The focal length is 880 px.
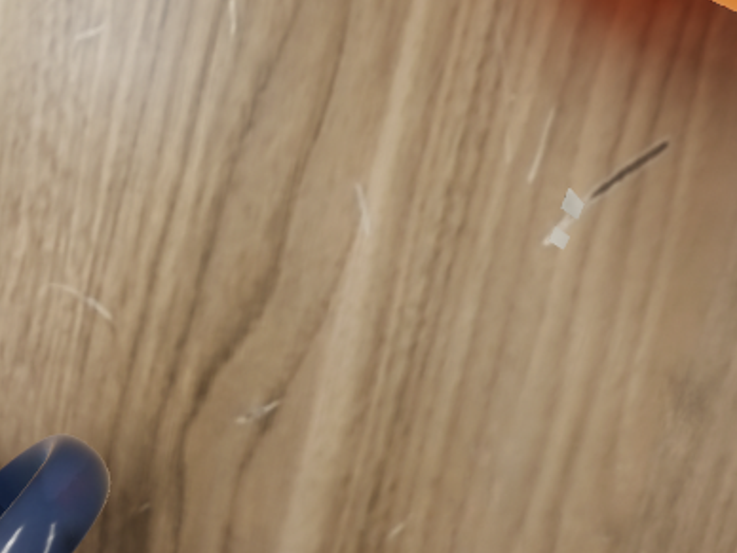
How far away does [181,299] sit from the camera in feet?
0.774

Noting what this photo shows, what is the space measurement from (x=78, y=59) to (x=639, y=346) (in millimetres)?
167

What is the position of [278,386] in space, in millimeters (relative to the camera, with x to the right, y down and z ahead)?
(-26, 31, 245)

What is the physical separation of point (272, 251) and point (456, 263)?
1.92 inches

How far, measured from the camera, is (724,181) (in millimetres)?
253

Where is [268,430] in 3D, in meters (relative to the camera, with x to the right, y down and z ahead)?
(-0.029, 0.044, 0.247)

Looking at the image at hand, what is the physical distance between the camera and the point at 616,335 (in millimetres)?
257

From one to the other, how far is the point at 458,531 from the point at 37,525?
143 mm

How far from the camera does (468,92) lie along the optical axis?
0.781 feet

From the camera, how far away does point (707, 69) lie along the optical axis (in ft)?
0.809

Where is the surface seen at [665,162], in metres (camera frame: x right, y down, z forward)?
(0.072, -0.028, 0.250)

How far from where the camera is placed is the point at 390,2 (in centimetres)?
23.1

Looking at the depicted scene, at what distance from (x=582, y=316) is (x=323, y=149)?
83mm

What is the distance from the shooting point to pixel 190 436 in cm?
24.4

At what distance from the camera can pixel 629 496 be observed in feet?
0.874

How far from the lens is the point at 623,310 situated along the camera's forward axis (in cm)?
25.6
